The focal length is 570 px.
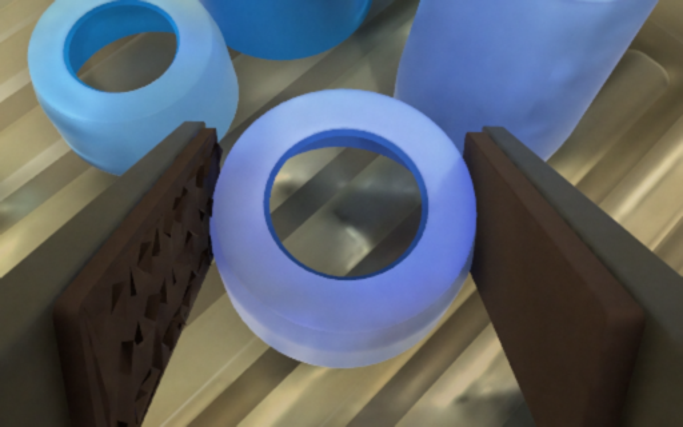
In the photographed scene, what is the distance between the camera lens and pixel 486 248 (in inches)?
3.12

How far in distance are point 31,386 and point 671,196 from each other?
14.0cm

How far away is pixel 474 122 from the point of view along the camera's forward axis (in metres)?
0.111

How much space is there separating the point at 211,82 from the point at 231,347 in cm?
5.7

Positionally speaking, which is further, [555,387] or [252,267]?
[252,267]

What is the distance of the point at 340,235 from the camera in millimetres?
131

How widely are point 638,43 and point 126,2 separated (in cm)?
13.2

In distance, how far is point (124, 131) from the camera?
0.383 feet

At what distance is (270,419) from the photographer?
11.6 centimetres

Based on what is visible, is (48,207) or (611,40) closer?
(611,40)

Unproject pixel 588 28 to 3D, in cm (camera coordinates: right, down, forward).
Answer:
(3.7, -2.8, 8.5)

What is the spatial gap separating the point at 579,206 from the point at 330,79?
9.7cm

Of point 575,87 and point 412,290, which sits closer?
point 412,290

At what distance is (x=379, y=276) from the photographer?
8.0 cm

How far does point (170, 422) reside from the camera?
0.116 meters

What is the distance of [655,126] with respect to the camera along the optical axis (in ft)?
0.478

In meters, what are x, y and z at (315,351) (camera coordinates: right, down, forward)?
(-0.004, 0.021, 0.085)
